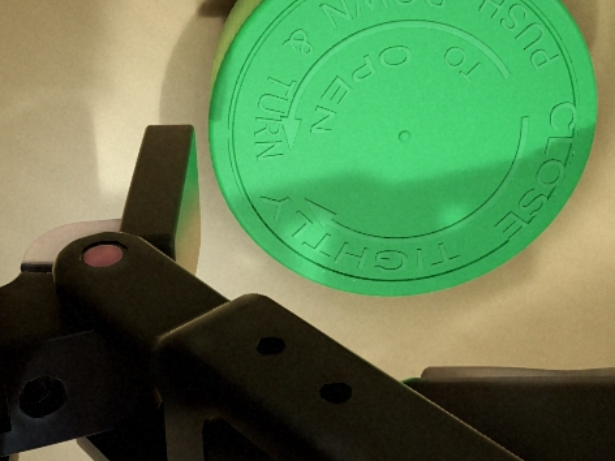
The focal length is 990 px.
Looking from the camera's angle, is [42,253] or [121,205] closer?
[42,253]

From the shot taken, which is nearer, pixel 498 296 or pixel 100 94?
pixel 100 94

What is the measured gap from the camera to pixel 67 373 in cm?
11.1

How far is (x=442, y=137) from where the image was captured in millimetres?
176

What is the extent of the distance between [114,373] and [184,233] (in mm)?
26

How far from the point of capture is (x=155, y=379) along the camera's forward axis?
9.9 cm

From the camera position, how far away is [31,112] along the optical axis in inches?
7.47

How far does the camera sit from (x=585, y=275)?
0.215 m

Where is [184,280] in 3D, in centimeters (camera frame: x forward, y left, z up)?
(10.7, 1.3, -0.5)

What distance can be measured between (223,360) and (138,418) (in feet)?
0.109

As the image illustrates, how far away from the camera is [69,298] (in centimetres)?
10.9

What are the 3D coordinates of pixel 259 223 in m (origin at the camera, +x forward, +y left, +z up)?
(0.182, 0.009, 0.001)

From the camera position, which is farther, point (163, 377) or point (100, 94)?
point (100, 94)

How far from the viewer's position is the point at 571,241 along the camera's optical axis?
0.690 ft

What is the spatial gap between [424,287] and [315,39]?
55 mm

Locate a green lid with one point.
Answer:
(418, 166)

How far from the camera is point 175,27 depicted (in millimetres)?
183

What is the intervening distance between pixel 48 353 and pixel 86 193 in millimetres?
94
